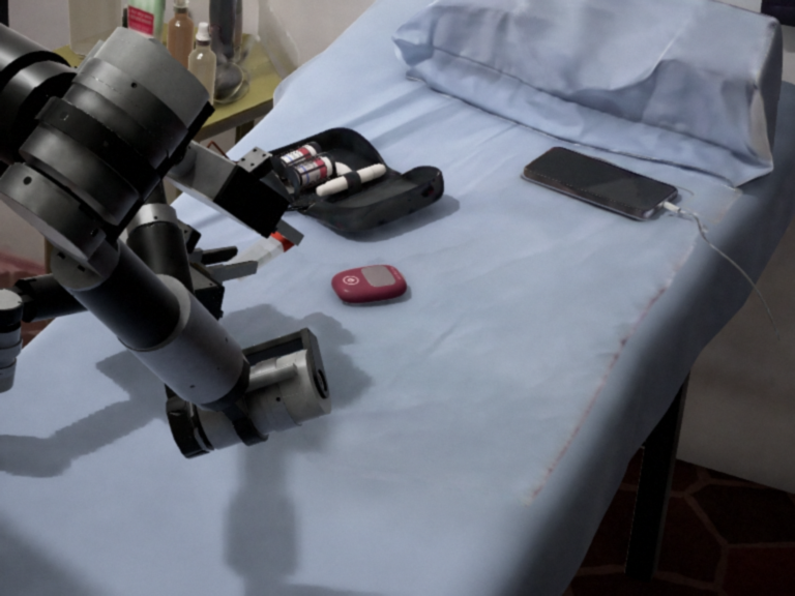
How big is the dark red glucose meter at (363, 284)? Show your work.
Actual span: about 8.1 cm
Edge pixels: (333, 289), (405, 279)
Span in pixels = sqrt((405 - 333)^2 + (289 - 279)^2) = 73 px
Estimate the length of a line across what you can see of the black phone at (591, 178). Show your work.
Actual span: about 17.2 cm
Edge pixels: (534, 159), (663, 204)
Span in pixels = sqrt((663 - 534)^2 + (204 - 159)^2) = 137 px
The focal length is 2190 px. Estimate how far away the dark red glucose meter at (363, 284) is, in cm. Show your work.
Depth = focal length * actual span / span in pixels = 2190 * 8.1 / 73 = 243.0 cm
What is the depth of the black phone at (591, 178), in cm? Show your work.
Depth = focal length * actual span / span in pixels = 2190 * 17.2 / 137 = 274.9 cm
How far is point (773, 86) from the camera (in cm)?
271.9
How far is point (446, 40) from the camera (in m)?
2.78
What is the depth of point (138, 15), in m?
3.11
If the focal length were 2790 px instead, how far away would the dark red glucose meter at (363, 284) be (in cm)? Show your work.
Depth = focal length * actual span / span in pixels = 2790 * 8.1 / 73 = 309.6 cm
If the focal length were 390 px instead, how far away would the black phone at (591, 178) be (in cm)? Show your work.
Depth = focal length * actual span / span in pixels = 390 * 17.2 / 137 = 49.0 cm
